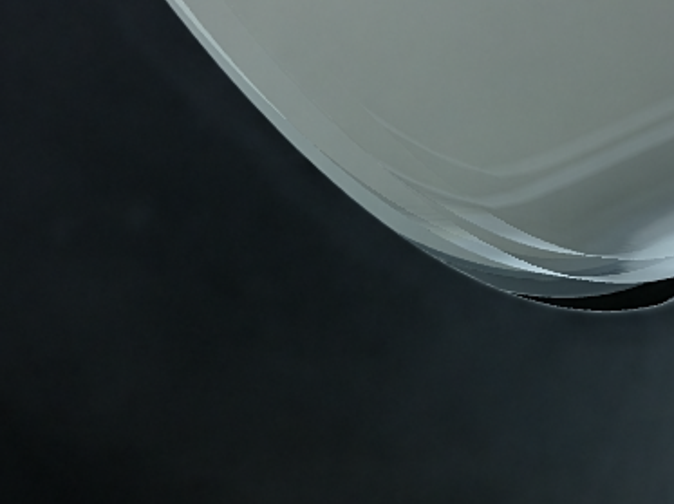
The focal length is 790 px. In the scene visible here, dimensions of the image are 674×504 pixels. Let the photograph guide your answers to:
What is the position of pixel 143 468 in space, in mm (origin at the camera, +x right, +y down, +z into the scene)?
(-25, 28, 104)

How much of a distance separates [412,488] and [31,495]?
0.061m

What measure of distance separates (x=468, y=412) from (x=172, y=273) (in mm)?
61

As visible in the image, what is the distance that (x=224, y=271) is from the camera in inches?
4.24

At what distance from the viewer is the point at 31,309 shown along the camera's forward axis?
0.311 feet

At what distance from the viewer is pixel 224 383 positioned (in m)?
0.109

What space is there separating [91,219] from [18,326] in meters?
0.014

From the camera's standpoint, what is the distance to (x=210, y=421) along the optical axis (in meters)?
0.108

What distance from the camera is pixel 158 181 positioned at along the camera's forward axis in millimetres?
102

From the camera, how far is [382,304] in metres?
0.123

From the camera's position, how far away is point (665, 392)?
0.580 ft

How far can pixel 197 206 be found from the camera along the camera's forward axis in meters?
0.105

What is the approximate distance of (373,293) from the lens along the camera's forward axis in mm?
122

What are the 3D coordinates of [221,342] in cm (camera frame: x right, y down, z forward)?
(-1.5, 1.2, 10.8)

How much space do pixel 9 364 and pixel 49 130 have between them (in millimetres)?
26

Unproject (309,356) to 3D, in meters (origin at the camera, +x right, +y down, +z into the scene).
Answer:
(-0.004, 0.016, 0.117)
